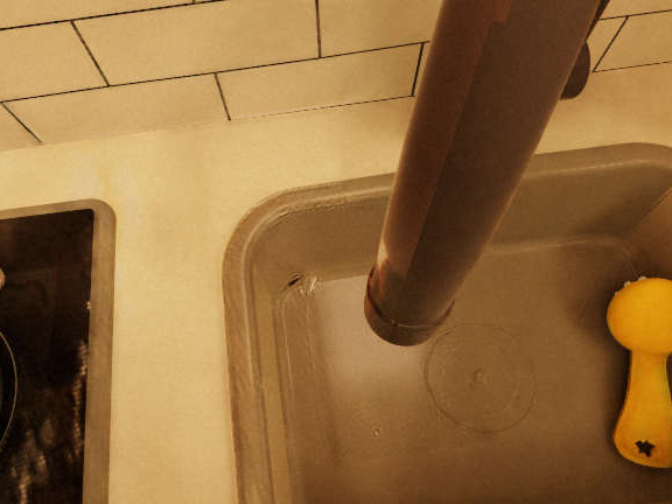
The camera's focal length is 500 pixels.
Measured from the camera, the yellow brush at x=646, y=331 is 10.1 in away.
In terms of distance to the camera, between point x=53, y=438 and point x=183, y=231 the larger belongs to point x=183, y=231.
The image puts point x=43, y=207 at a depth of 9.3 in.
The estimated depth of point x=491, y=205 from the camera is 3.2 in.
In this photo, of point x=60, y=400 and point x=560, y=253, the one closer to the camera is point x=60, y=400.
